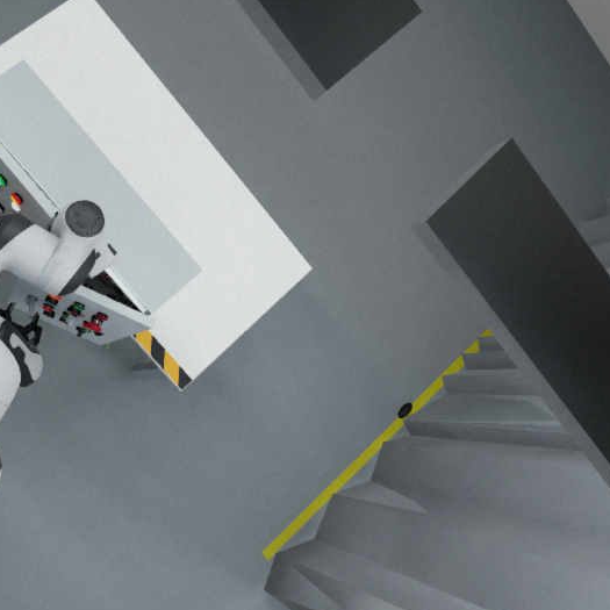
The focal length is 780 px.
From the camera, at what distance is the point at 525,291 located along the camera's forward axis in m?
0.836

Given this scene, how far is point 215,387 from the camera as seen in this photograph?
3512mm

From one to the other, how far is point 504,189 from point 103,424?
108.79 inches

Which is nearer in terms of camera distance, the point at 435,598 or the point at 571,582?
the point at 571,582

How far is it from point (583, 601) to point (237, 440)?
1.790 meters

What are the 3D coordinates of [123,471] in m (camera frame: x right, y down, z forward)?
(-0.777, 0.712, 3.319)

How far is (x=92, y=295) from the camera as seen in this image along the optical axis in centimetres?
172.6

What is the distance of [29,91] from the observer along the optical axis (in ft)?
5.634

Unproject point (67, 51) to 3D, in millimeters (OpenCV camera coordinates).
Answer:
(-774, -826, 2569)

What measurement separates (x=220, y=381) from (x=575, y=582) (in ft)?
6.005

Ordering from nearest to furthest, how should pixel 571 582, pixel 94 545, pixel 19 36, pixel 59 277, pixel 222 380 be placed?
pixel 59 277 → pixel 571 582 → pixel 19 36 → pixel 94 545 → pixel 222 380

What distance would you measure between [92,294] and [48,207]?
211 millimetres

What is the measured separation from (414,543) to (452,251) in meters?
2.325

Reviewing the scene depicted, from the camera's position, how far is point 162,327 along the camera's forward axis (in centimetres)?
260.1

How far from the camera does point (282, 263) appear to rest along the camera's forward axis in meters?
2.793

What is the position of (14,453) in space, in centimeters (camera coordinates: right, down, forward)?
(-118.5, 60.6, 315.7)

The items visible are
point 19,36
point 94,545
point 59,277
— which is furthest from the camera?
point 94,545

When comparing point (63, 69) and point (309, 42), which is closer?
point (309, 42)

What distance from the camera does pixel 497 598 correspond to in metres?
2.397

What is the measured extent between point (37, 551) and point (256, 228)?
162.2cm

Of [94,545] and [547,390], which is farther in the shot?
[94,545]

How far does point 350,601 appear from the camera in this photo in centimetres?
278.7

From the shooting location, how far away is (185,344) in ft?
8.616
